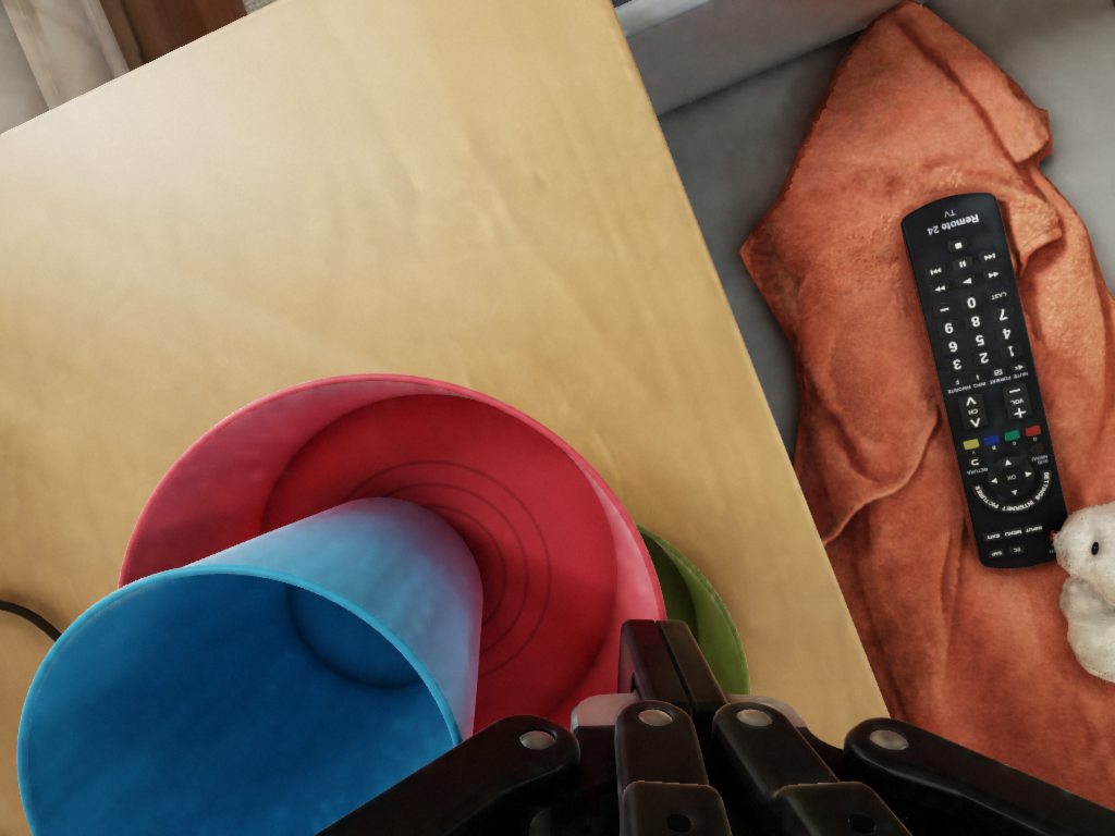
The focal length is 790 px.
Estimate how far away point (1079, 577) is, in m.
0.429
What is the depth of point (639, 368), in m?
0.269
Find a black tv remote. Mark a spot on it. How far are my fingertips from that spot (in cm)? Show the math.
Where the fingertips would meet: pixel (649, 664), depth: about 16.5 cm
Black tv remote: pixel (987, 435), depth: about 44.8 cm
Forward = object depth - fingertip depth = 44.8 - 16.5 = 28.3 cm
Right of the fingertips: about 22.4 cm
Down from the fingertips: about -4.1 cm
Total distance = sqrt(forward^2 + right^2 + down^2) = sqrt(28.3^2 + 22.4^2 + (-4.1)^2) = 36.3 cm
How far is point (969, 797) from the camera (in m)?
0.104
